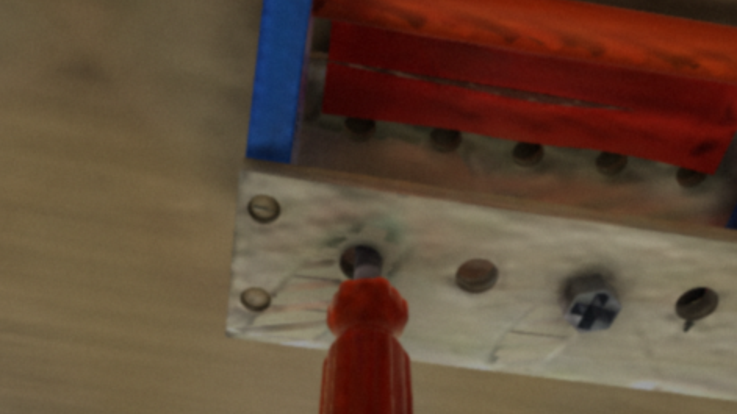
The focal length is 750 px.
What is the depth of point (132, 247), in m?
0.399
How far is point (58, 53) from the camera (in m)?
0.338
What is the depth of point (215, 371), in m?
0.450
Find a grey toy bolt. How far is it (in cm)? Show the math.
Pixel: (581, 297)
Edge pixels: (568, 282), (610, 324)
Size in the image = √((610 − 568)² + (324 − 282)²) = 59 px
Physical size ≈ 2.1 cm
Distance from the camera = focal length × physical size / size in the image = 750 × 2.1 / 59 = 26.7 cm
